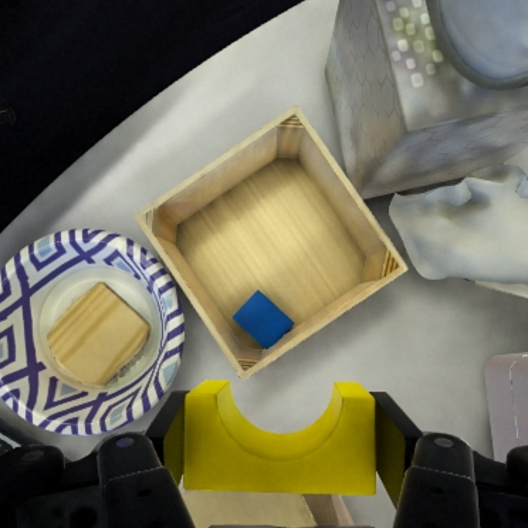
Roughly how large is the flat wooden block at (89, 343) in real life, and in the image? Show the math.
Real size: about 7.3 cm
Edge pixels: (63, 370), (129, 305)
Size in the image = sqrt((129 - 63)^2 + (370 - 305)^2) = 93 px
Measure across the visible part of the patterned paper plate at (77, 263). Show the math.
Real size: about 14.9 cm
Edge pixels: (82, 228), (82, 435)
Size in the image = 435 - 228 = 207 px
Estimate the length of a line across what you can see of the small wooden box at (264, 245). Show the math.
Real size: about 13.1 cm
Edge pixels: (188, 297), (353, 186)
Size in the image = sqrt((353 - 188)^2 + (297 - 186)^2) = 199 px
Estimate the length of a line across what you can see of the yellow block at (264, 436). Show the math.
Real size: about 5.9 cm
Edge pixels: (184, 436), (376, 438)
Size in the image = sqrt((376 - 184)^2 + (438 - 436)^2) = 192 px
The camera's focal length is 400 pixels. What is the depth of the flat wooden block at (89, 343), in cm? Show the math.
Distance from the camera = focal length * real size / size in the image = 400 * 7.3 / 93 = 31.4 cm
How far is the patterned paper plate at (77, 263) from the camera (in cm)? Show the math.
Distance from the camera = focal length * real size / size in the image = 400 * 14.9 / 207 = 28.8 cm
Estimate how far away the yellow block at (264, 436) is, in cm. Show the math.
Distance from the camera = focal length * real size / size in the image = 400 * 5.9 / 192 = 12.3 cm
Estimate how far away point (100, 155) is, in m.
0.33
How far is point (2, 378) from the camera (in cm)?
28.8
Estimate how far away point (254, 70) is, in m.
0.33
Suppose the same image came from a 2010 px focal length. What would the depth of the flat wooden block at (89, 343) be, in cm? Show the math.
Distance from the camera = focal length * real size / size in the image = 2010 * 7.3 / 93 = 157.8 cm
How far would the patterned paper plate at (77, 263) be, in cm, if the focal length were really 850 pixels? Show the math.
Distance from the camera = focal length * real size / size in the image = 850 * 14.9 / 207 = 61.2 cm
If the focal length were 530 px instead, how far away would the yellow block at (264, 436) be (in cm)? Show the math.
Distance from the camera = focal length * real size / size in the image = 530 * 5.9 / 192 = 16.3 cm
